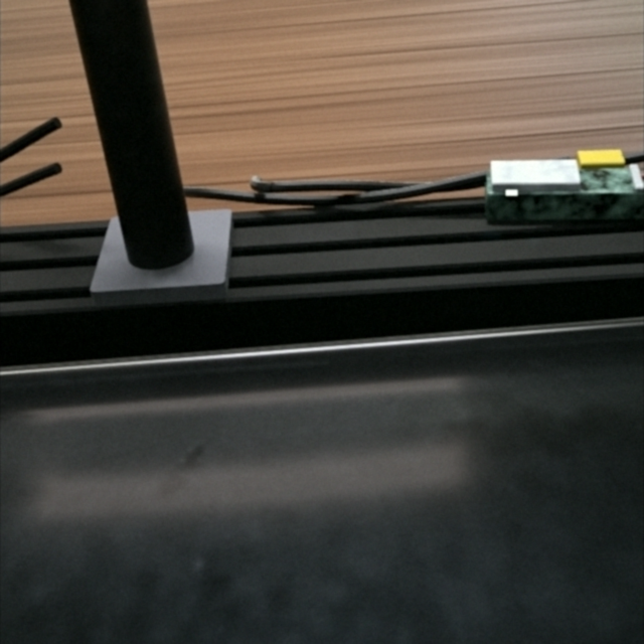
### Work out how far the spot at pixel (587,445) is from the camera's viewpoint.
Depth: 299 millimetres.

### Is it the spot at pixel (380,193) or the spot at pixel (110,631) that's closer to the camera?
The spot at pixel (110,631), it seems.

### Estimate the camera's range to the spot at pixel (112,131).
It's 348 millimetres away.

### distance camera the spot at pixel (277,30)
Maybe 672 millimetres.

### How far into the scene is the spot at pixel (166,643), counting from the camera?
I'd estimate 256 millimetres.

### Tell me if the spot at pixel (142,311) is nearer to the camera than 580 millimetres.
yes

